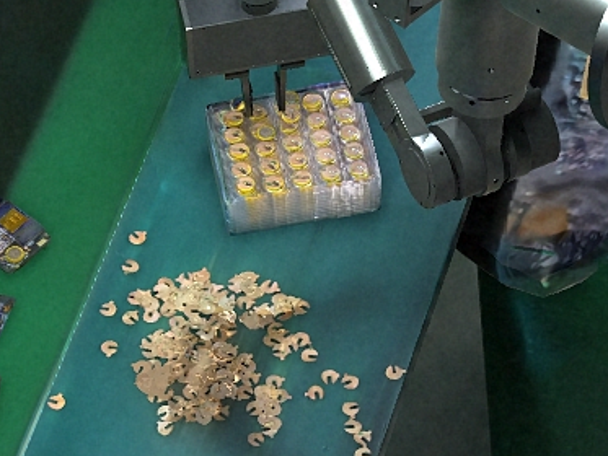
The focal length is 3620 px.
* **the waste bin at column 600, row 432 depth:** 445cm
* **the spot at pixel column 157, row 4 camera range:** 420cm
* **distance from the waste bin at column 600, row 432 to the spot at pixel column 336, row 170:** 67cm
